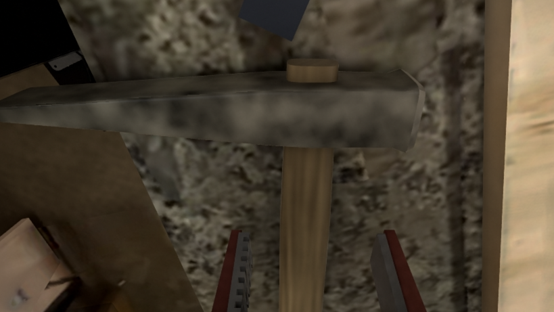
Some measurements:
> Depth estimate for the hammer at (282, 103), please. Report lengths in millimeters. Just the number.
121
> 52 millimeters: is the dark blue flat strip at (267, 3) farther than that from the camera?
yes
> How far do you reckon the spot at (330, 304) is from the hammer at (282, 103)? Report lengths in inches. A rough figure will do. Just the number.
6
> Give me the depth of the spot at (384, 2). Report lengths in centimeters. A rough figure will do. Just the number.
13
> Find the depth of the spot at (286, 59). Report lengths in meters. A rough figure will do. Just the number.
0.14
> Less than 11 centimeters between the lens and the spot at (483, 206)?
no
